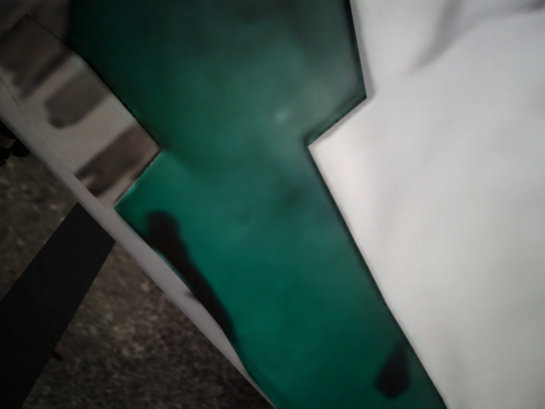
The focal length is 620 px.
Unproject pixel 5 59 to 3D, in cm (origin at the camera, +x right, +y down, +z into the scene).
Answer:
(-7.5, -4.1, 17.5)

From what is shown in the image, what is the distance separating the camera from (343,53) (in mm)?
170

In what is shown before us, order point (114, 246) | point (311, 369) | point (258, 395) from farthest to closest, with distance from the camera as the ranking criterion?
point (258, 395)
point (114, 246)
point (311, 369)

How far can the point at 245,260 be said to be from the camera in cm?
20.0

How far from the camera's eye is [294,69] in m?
0.173

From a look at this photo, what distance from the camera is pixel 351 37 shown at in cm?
16.8

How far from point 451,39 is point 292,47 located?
0.042 meters

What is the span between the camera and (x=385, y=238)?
0.189 metres

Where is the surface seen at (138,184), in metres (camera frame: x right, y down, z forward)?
(-0.041, -0.006, 0.190)

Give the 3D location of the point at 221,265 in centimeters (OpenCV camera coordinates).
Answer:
(-1.7, 2.0, 20.1)

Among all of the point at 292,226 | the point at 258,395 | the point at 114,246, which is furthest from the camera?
the point at 258,395

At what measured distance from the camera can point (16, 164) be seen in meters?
1.157

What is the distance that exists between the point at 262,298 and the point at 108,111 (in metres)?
0.077

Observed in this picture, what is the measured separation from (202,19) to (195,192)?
5.1 centimetres

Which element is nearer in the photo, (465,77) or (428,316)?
(465,77)

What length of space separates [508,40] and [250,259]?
0.098m

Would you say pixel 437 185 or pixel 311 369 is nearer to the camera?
pixel 437 185

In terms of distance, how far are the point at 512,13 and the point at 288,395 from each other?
0.144m

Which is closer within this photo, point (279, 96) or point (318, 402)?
point (279, 96)

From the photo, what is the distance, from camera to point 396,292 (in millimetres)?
197

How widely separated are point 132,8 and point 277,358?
0.403 feet

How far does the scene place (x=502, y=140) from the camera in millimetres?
175

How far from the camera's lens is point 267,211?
0.192 metres
